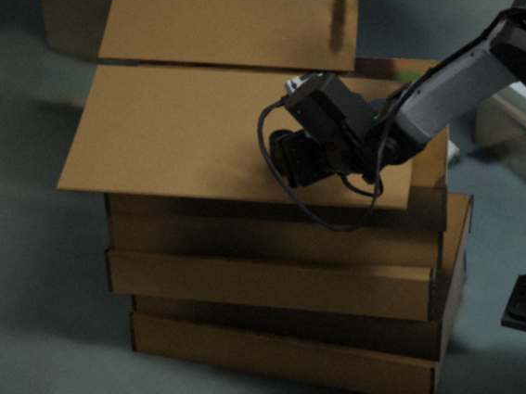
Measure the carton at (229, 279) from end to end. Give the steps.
Physical size ≈ 47.2 cm
Edge pixels: (106, 271), (433, 294)
Size in pixels = √((433 − 106)² + (294 − 271)²) = 328 px
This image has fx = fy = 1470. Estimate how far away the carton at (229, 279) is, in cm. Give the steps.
Depth = focal length × physical size / size in pixels = 1470 × 47.2 / 328 = 211.5 cm
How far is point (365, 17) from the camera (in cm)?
303.9
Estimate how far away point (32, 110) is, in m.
2.787
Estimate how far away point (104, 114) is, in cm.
207.0
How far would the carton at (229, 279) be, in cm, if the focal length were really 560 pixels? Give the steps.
Depth = focal length × physical size / size in pixels = 560 × 47.2 / 328 = 80.6 cm
